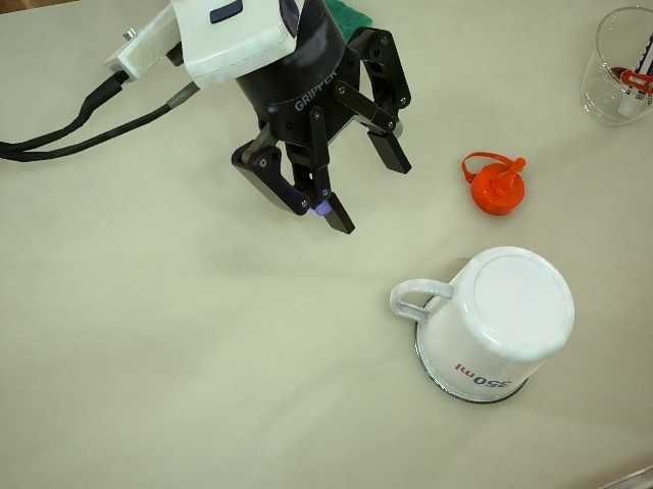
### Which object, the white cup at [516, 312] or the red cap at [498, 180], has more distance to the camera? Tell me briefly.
Looks like the red cap.

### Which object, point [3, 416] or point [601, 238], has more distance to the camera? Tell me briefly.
Looks like point [601, 238].

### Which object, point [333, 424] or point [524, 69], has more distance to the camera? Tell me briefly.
Looks like point [524, 69].

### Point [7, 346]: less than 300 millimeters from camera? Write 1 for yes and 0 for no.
0

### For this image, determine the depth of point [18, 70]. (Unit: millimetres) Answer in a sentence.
I'd say 847 millimeters.

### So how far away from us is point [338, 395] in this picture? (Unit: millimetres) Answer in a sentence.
Its depth is about 797 millimeters.

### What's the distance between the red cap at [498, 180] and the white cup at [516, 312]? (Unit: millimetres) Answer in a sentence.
The distance is about 159 millimeters.

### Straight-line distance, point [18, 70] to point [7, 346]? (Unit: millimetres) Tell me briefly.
Roughly 225 millimeters.

